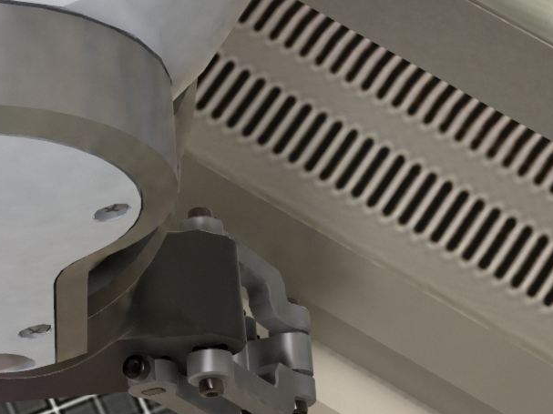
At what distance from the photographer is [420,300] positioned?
24.94 inches

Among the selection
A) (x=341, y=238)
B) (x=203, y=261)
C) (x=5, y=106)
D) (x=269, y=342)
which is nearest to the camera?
(x=5, y=106)

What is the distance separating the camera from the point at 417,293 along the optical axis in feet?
2.077

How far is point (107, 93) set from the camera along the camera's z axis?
0.996ft

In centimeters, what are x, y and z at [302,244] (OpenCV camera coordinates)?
(0.7, 1.0, 64.3)

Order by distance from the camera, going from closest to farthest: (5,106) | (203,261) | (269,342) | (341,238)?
1. (5,106)
2. (203,261)
3. (269,342)
4. (341,238)

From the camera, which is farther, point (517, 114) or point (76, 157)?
point (517, 114)

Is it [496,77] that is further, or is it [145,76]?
[496,77]

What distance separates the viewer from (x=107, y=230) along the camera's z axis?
32.6 centimetres

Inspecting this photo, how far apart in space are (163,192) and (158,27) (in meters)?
0.022

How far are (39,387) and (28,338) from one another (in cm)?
16.3

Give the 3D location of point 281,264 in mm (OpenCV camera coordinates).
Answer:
(1, 16, 648)

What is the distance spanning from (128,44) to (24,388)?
22.4 cm

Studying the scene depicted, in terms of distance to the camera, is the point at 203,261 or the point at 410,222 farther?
the point at 410,222

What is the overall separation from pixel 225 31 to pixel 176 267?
170 mm

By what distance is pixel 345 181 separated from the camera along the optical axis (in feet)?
2.118

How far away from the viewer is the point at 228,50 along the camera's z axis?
0.662m

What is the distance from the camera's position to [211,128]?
651 mm

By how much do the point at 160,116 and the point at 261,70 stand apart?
1.139 feet

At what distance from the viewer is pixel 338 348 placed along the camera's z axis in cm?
66.2

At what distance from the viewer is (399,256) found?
0.636 meters

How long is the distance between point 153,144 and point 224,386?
0.208m

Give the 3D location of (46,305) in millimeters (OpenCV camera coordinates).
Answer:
(-34, 15, 351)
